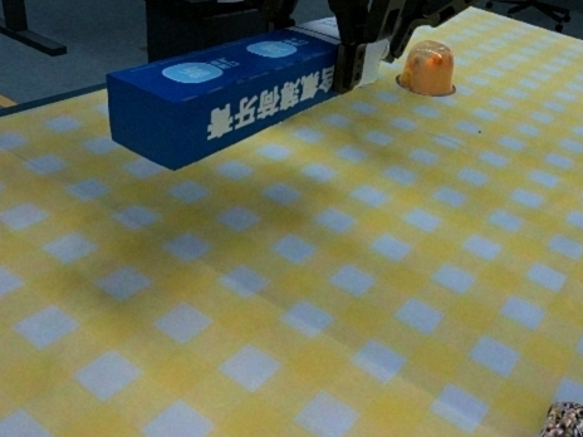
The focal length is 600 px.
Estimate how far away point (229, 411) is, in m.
0.32
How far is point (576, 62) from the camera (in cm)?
101.0
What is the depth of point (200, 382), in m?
0.34
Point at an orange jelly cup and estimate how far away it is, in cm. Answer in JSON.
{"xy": [435, 57], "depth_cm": 76.6}
